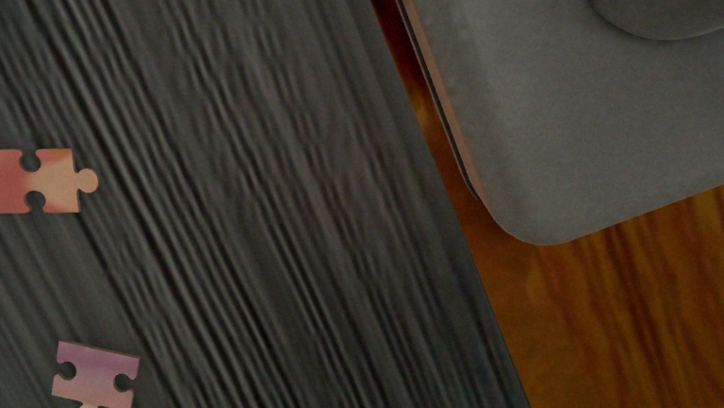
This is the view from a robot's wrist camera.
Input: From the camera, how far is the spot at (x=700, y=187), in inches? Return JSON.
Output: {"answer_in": 25}
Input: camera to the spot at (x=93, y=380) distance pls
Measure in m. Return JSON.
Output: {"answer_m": 0.18}
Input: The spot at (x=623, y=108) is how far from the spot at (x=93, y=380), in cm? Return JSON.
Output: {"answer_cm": 55}
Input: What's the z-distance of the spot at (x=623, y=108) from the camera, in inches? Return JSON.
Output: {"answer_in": 24}
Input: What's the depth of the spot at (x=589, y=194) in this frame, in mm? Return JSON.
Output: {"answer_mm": 627}
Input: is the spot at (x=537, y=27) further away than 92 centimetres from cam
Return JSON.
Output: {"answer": false}
